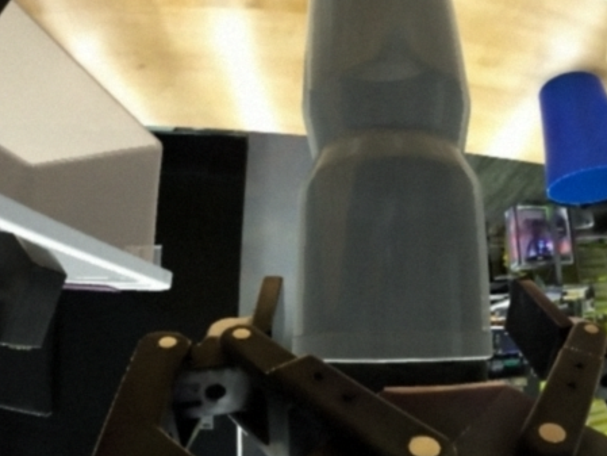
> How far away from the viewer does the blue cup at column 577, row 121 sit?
290 mm
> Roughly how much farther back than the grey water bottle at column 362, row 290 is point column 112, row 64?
208 mm
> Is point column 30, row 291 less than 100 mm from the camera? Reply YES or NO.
NO
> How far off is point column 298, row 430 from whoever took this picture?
91 mm
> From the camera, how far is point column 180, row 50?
322 mm
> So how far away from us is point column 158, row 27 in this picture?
295 mm
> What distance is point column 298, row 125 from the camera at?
432 mm
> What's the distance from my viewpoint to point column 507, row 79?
332 mm
